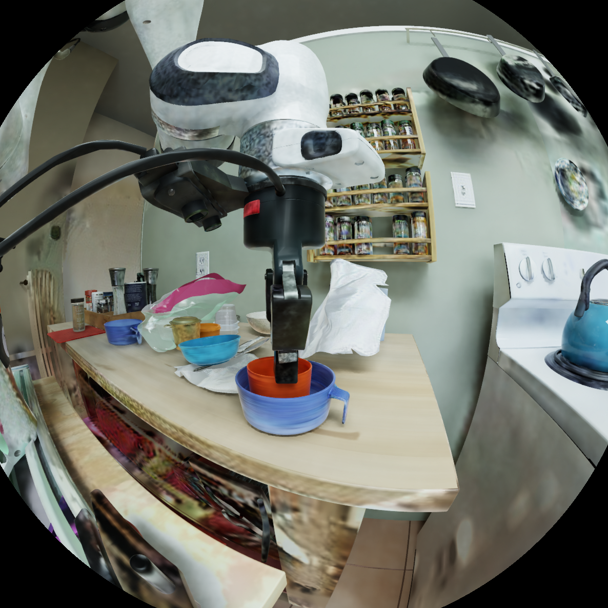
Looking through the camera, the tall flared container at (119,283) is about 595 mm away.
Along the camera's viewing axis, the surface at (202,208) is 156 mm out.
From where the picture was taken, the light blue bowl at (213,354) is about 352 mm away.
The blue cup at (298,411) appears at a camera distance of 202 mm.
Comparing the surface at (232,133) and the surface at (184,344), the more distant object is the surface at (184,344).
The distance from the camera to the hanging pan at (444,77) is 341 mm.
